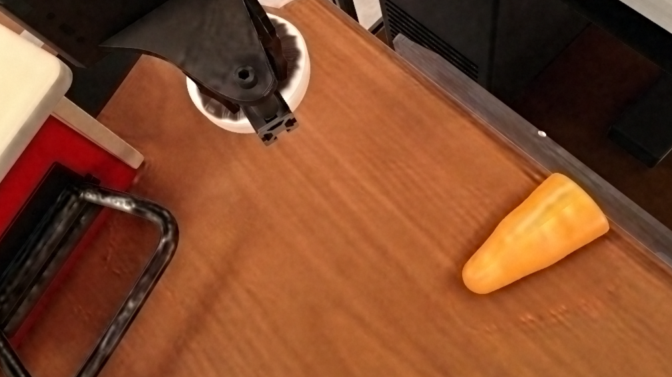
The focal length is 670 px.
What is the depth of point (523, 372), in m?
0.275
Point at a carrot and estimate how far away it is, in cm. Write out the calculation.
Position in the image: (570, 210)
Opposite edges: (462, 272), (590, 196)
Span in the image = sqrt((590 - 462)^2 + (272 - 196)^2) = 149 px
Actual span ≈ 5.9 cm
Depth = focal length * actual span / span in the image = 670 * 5.9 / 149 = 26.5 cm
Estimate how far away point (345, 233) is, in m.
0.315
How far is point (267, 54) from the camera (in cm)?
21.3
